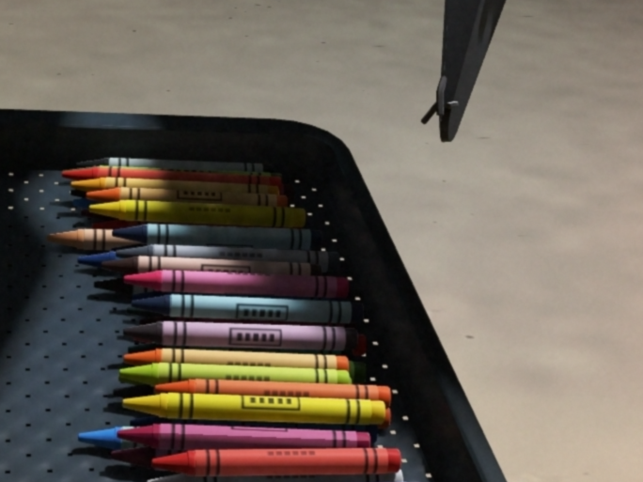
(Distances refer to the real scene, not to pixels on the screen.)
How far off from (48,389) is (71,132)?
0.560 feet

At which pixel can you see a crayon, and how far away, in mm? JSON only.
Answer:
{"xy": [277, 462], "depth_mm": 420}

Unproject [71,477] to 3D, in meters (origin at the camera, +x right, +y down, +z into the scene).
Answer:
(-0.078, 0.074, 0.425)

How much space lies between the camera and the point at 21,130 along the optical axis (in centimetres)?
59.6

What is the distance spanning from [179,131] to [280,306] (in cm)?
14.3

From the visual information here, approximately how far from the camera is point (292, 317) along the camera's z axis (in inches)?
19.70

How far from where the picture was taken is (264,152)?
62.4 centimetres

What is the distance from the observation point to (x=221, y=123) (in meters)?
0.621

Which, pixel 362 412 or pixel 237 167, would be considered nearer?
pixel 362 412

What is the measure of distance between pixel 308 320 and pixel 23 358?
0.104 m

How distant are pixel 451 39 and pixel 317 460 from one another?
0.266 m

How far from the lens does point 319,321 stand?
19.84 inches

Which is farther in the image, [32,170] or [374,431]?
[32,170]

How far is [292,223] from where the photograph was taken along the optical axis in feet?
1.853

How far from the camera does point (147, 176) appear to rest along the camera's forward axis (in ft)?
1.898

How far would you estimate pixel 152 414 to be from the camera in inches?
18.04

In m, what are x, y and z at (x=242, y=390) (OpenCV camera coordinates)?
(-0.026, 0.050, 0.450)

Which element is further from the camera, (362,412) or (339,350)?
(339,350)
